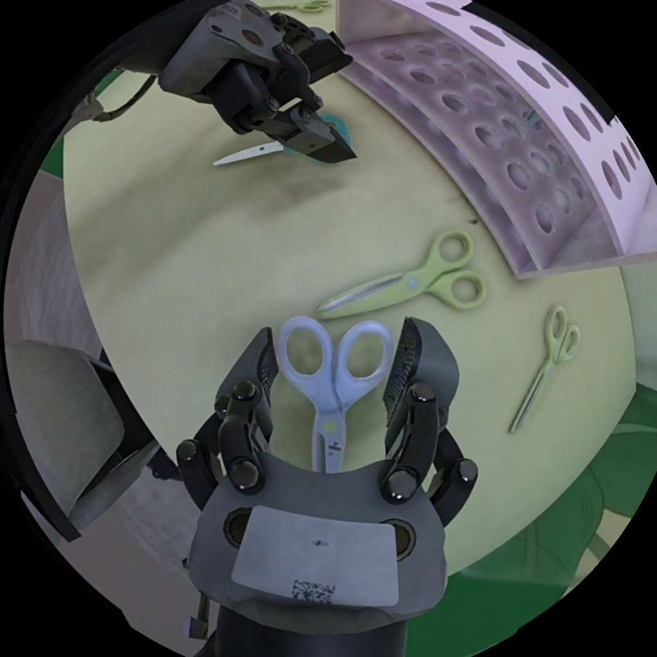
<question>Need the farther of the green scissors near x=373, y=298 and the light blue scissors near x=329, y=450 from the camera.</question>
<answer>The green scissors.</answer>
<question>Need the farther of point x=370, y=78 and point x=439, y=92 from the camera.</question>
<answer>Point x=370, y=78.</answer>
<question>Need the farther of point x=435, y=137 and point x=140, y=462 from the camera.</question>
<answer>Point x=140, y=462.</answer>
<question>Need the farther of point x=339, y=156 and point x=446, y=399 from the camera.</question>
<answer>Point x=339, y=156.</answer>
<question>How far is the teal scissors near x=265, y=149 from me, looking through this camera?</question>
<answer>16.3 cm.</answer>
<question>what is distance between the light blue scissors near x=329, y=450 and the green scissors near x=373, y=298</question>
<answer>10.4 cm.</answer>
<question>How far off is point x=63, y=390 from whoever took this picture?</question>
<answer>14.2 cm.</answer>
